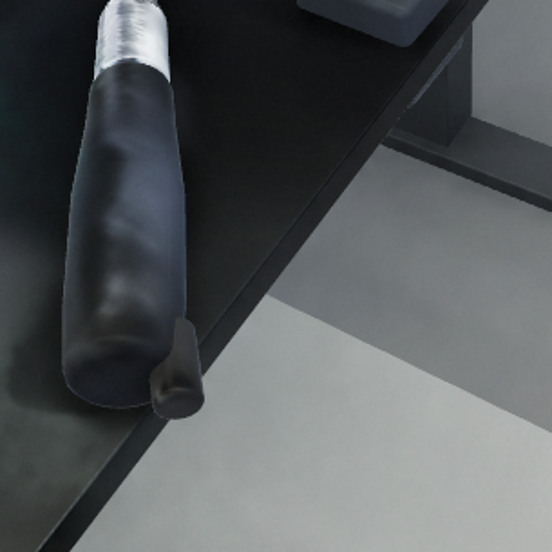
Point (314, 31) from the black cylinder seen at (107, 350), distance, in inches? Round it. 7 inches or so.
Distance from point (518, 169) to point (261, 13), in inches? Round it. Close to 35 inches.
Estimate depth: the black cylinder seen at (107, 350). [inches] Round it. The black cylinder seen at (107, 350) sits about 14 inches away.
